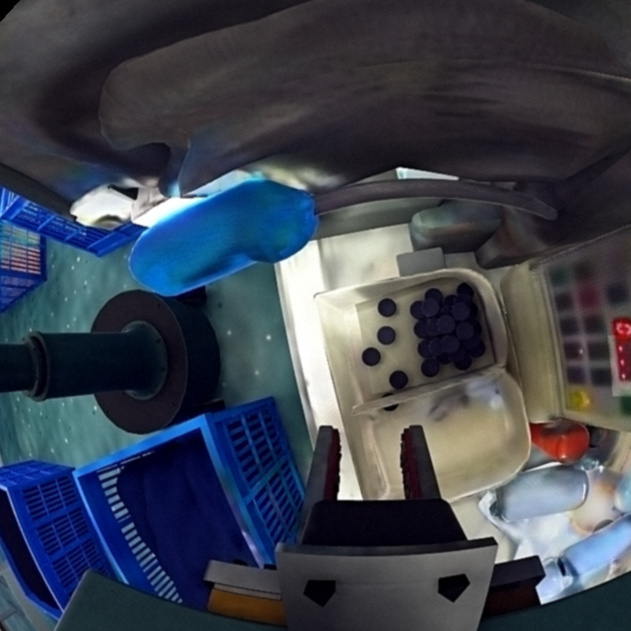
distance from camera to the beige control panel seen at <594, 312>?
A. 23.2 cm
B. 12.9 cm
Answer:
B. 12.9 cm
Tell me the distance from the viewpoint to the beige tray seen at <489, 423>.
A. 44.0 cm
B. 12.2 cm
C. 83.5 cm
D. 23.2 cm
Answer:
D. 23.2 cm
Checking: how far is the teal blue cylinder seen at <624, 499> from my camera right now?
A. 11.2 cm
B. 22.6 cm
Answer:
B. 22.6 cm
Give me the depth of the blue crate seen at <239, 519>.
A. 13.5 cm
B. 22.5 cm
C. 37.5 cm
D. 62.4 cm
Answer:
D. 62.4 cm
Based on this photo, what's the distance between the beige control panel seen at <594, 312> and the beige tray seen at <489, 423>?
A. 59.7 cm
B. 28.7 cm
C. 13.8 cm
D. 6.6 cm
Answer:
C. 13.8 cm
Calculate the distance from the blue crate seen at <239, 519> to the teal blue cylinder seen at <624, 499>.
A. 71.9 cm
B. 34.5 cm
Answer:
A. 71.9 cm
